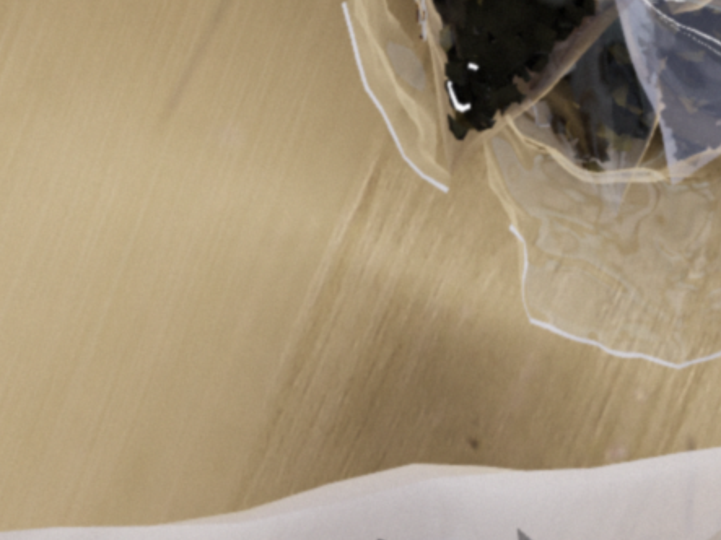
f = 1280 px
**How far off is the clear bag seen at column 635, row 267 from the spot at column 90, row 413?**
12.7 cm

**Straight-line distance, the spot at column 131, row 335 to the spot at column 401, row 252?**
6.4 cm

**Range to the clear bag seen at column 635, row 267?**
25.0 cm

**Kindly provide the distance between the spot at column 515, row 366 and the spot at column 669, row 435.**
3.8 cm

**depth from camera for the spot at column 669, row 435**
28.2 cm

